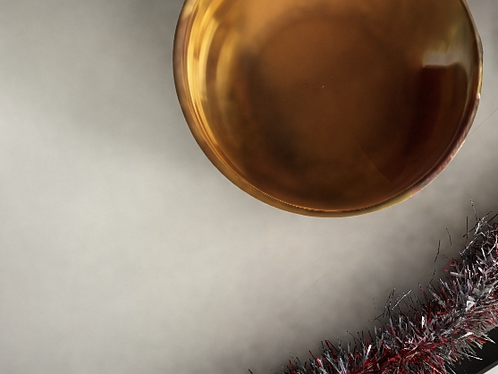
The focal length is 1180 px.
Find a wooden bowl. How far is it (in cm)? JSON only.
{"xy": [303, 36], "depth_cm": 127.1}
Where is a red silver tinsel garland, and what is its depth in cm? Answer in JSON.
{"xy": [391, 360], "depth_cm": 119.1}
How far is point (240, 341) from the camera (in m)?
1.25
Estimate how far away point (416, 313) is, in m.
1.20
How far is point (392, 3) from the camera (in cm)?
123.8
